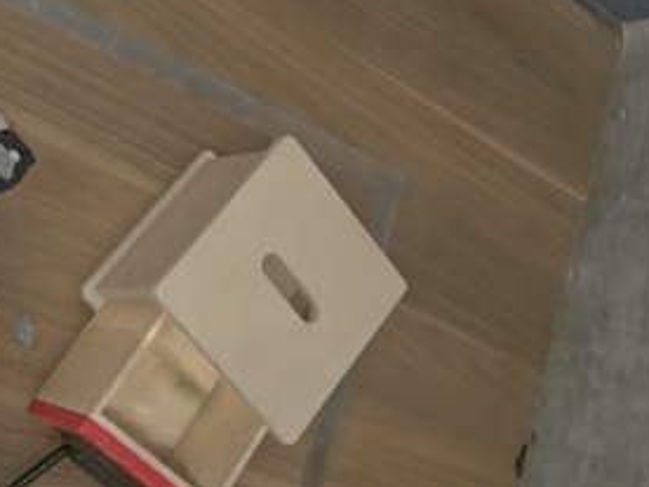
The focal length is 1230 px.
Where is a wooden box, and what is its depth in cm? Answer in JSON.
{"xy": [297, 245], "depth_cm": 82.2}
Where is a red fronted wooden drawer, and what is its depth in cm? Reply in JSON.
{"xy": [114, 408], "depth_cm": 85.2}
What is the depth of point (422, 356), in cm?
102.8
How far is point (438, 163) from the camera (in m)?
1.049
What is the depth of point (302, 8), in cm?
97.4
